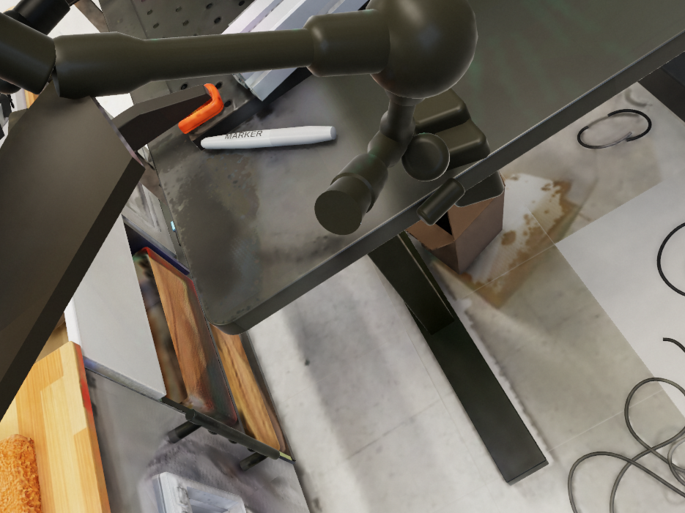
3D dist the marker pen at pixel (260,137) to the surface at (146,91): 6.5 inches.
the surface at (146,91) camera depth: 23.0 inches.
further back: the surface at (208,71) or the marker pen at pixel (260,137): The marker pen at pixel (260,137).
